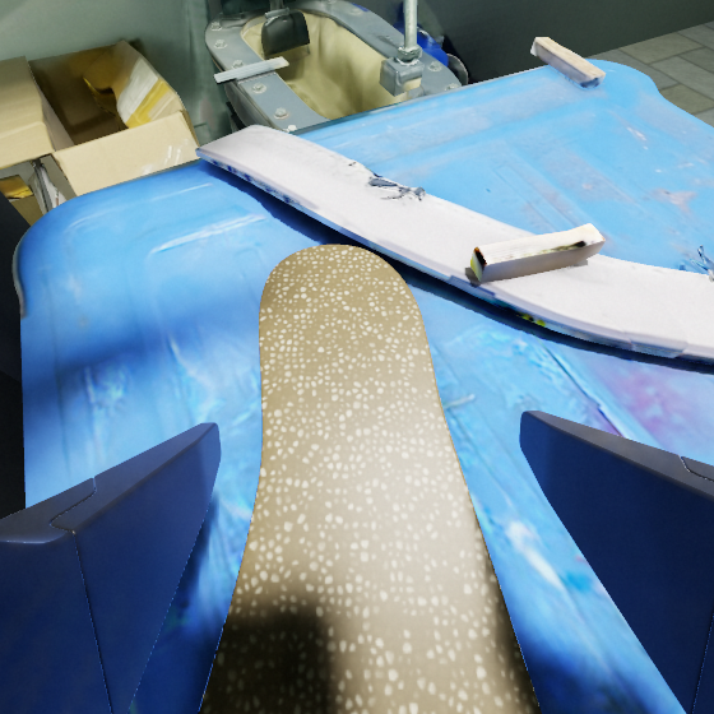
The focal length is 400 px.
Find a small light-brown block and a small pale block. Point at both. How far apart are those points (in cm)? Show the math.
Small light-brown block: at (568, 60), depth: about 27.5 cm
Small pale block: at (564, 255), depth: about 17.0 cm
Offset in the image plane: about 16.3 cm
Depth offset = 27.5 - 17.0 = 10.5 cm
Total distance = sqrt(offset in the image plane^2 + depth offset^2) = sqrt(16.3^2 + 10.5^2) = 19.4 cm
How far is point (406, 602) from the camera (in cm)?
10.8
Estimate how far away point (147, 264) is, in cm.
20.0
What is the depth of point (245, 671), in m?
0.101
